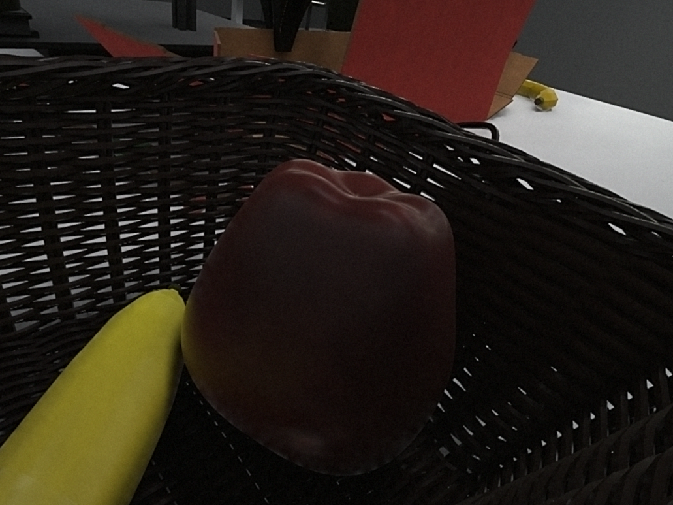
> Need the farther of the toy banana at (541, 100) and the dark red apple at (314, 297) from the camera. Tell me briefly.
The toy banana sits farther back.
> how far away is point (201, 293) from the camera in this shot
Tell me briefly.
About 11.4 cm from the camera.
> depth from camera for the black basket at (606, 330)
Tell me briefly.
11.8 cm, roughly.
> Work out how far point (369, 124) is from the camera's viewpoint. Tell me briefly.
Approximately 17.6 cm.
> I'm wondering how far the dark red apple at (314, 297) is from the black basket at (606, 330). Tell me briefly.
7.9 cm
